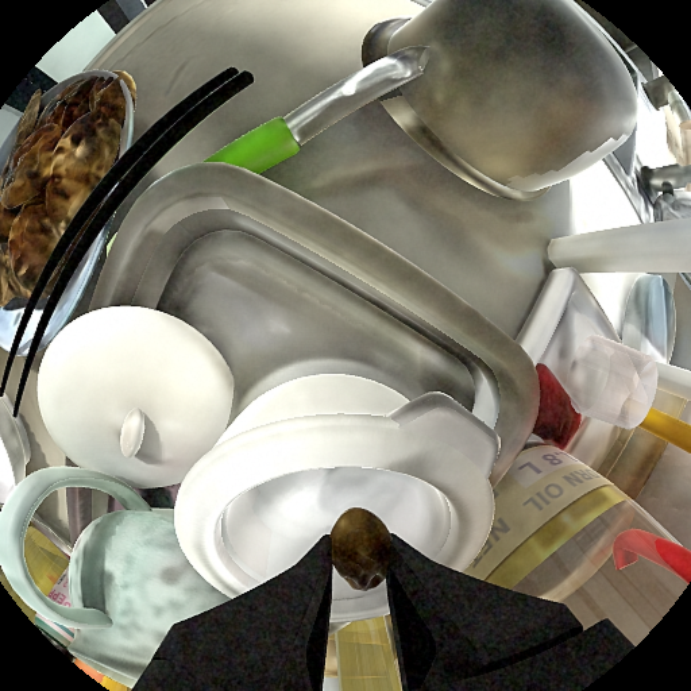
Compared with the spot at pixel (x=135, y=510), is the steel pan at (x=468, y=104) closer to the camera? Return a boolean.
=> true
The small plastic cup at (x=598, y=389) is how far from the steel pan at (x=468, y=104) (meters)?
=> 0.165 m
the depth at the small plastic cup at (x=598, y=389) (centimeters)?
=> 12.3 cm
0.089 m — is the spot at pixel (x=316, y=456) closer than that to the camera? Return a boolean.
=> true
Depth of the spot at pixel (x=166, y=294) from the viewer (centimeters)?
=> 12.1 cm
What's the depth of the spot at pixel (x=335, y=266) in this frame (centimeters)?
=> 11.2 cm
